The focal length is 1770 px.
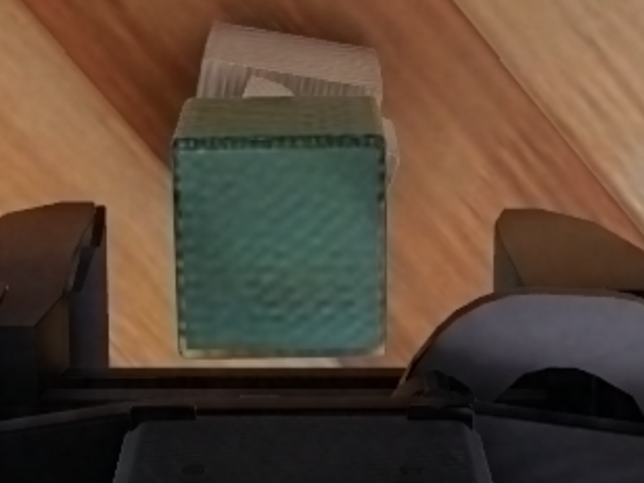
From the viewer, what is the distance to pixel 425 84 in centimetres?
31.2

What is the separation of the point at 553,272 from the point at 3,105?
0.160m

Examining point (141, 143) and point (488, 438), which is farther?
point (141, 143)

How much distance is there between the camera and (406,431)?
13.8 cm

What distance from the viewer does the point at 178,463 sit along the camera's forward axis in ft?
0.431

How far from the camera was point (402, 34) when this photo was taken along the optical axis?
30.9cm

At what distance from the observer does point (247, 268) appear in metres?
0.232

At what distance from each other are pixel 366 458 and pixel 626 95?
192 mm

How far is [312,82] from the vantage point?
0.280 m

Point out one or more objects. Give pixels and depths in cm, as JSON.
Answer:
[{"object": "green cube", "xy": [323, 210], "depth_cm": 22.9}]

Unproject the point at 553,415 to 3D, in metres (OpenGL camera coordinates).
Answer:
(0.019, -0.014, -0.143)

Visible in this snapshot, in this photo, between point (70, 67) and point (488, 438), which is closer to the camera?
point (488, 438)

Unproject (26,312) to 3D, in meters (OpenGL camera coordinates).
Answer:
(-0.027, -0.006, -0.160)

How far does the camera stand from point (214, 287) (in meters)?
0.232

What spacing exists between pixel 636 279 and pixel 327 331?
6.8 cm

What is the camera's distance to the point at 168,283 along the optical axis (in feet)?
1.055

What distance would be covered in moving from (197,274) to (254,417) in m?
0.092
